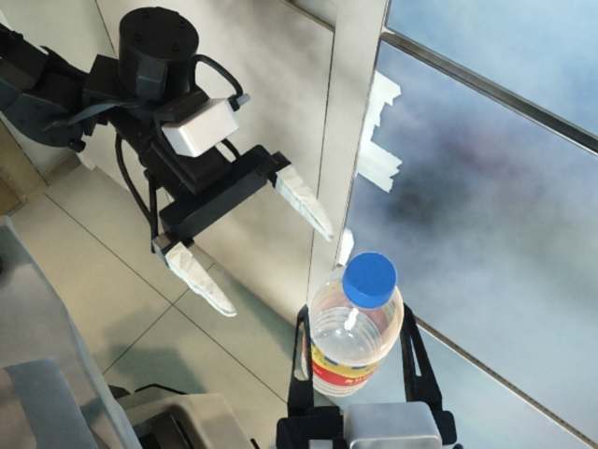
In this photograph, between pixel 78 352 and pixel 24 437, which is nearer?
pixel 24 437

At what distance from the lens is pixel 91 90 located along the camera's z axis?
15.73 inches

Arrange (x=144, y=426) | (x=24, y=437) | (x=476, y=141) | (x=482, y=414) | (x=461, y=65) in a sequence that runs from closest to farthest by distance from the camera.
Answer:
1. (x=461, y=65)
2. (x=476, y=141)
3. (x=24, y=437)
4. (x=482, y=414)
5. (x=144, y=426)

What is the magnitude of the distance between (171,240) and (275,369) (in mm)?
1062

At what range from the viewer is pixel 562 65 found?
0.937ft

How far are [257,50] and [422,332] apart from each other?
40.4 cm

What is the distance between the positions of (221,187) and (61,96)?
14.5 centimetres

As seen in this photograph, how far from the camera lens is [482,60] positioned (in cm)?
31.6

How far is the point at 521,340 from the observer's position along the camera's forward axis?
517 mm

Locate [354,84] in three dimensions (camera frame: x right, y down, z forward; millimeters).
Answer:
(59, -148, 550)

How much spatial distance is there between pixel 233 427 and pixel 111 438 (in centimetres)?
46.3

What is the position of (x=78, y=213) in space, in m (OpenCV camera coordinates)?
(-0.689, -0.034, 1.622)

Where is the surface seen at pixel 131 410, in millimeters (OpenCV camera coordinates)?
(-350, 387, 1080)

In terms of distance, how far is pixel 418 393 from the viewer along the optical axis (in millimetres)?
324

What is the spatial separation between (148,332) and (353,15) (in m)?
1.175

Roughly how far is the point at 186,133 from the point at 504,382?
488 millimetres

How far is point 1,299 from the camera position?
2.387 ft

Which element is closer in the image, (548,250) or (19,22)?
(548,250)

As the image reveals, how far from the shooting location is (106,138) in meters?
1.316

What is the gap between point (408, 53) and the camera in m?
0.351

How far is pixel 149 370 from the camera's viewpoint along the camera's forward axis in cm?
138.8

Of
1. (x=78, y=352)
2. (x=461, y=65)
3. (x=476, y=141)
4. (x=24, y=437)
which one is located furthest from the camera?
(x=78, y=352)

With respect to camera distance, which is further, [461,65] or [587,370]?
[587,370]
